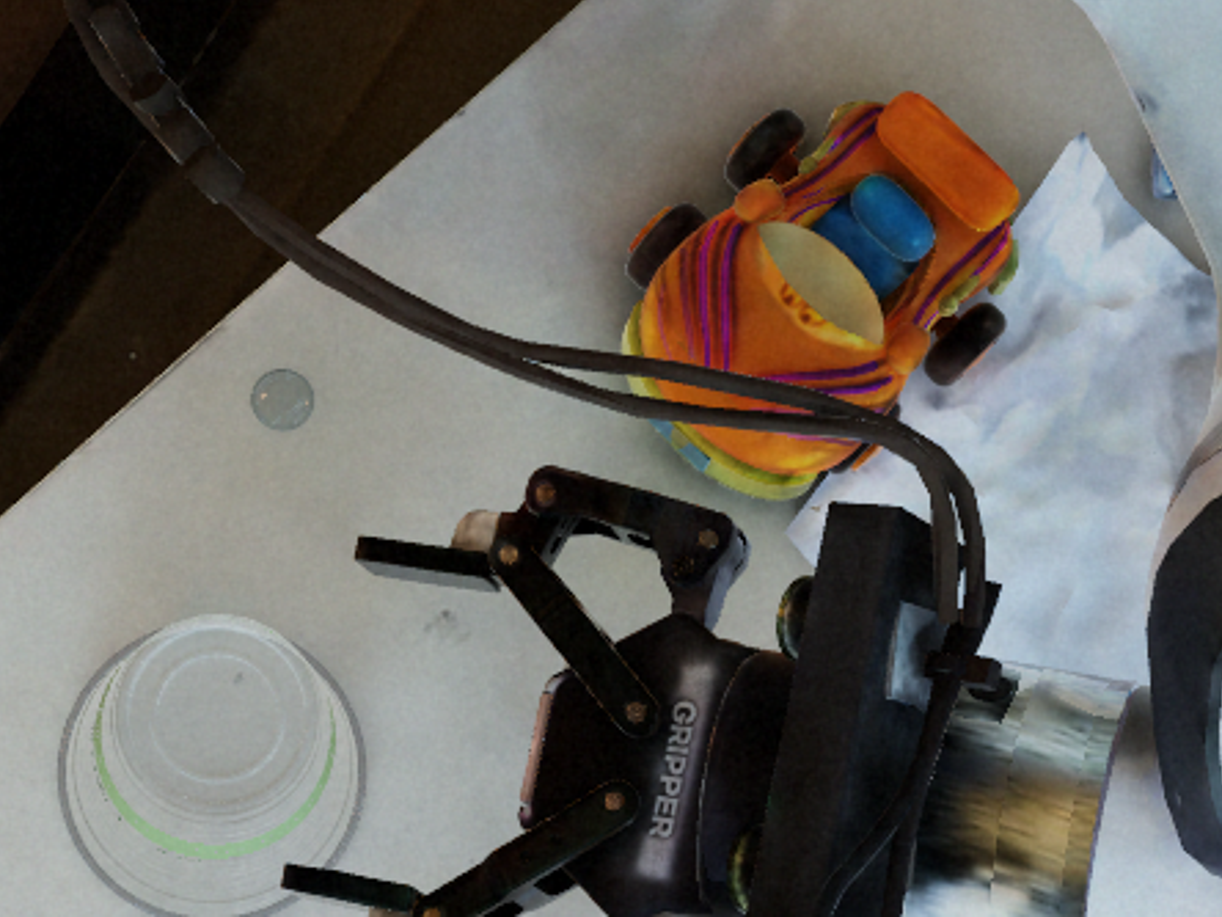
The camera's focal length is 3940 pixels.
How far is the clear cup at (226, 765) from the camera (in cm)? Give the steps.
Actual size ~ 8.9 cm
Endpoints: (57, 765), (365, 765)
Apparent size = 365 - 57 = 308 px
Depth = focal length * actual size / apparent size = 3940 * 8.9 / 308 = 113.9 cm
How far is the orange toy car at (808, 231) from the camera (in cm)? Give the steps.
Actual size ~ 10.0 cm
Endpoints: (686, 203), (1012, 280)
Apparent size = sqrt((1012 - 686)**2 + (280 - 203)**2) = 335 px
Depth = focal length * actual size / apparent size = 3940 * 10.0 / 335 = 117.6 cm
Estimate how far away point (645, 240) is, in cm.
117.3
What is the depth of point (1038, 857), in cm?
97.2
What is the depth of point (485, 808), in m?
1.16
